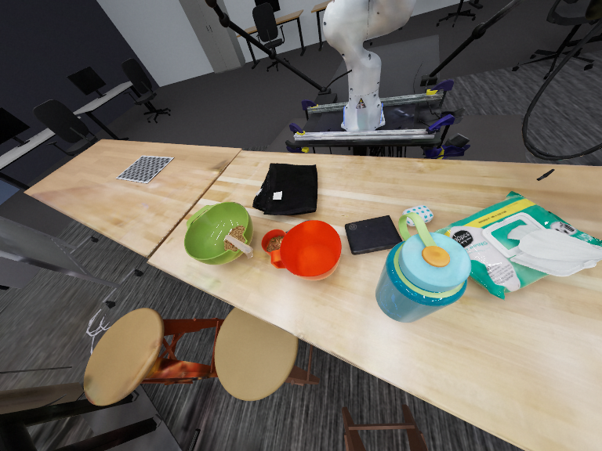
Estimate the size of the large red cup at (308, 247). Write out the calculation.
Real size ≈ 14.3 cm
Opposite edges: (297, 276), (320, 220)
Size in the image = sqrt((320 - 297)^2 + (276 - 220)^2) = 61 px
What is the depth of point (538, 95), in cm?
26.8
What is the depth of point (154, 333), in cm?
77.2
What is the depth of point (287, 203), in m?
0.557
